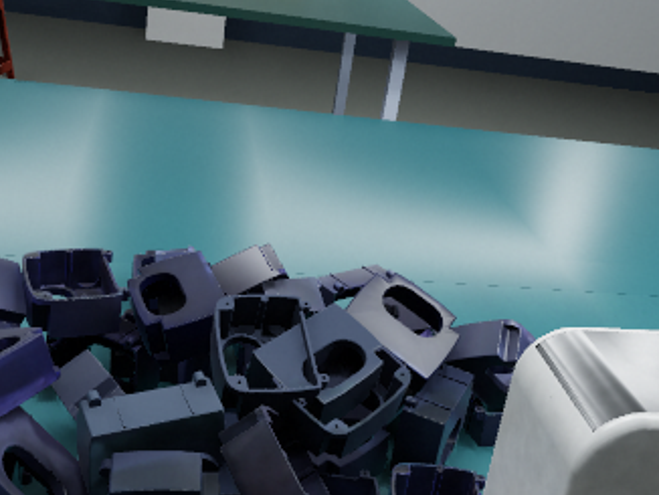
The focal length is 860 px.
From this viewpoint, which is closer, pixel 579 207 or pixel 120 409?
pixel 120 409

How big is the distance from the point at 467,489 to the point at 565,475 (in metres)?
0.418

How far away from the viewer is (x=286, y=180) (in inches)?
43.57

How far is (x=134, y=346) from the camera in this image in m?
0.596

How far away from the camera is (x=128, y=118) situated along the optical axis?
1245 mm

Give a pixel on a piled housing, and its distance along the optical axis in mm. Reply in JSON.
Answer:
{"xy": [191, 475], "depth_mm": 462}

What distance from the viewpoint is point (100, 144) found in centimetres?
112.8

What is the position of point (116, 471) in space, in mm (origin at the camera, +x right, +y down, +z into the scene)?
(-110, 116, 459)

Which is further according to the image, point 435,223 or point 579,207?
point 579,207

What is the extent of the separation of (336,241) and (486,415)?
1.198 ft

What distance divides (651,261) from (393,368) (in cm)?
59.4

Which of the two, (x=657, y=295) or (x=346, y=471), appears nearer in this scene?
(x=346, y=471)

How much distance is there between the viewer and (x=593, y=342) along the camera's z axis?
197 mm

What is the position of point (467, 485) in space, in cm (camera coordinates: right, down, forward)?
(9.3, 15.8, 57.5)

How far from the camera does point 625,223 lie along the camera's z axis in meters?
1.149

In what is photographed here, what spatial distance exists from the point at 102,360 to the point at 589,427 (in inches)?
22.10

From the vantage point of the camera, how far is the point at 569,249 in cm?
103.3

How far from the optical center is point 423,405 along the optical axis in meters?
0.580
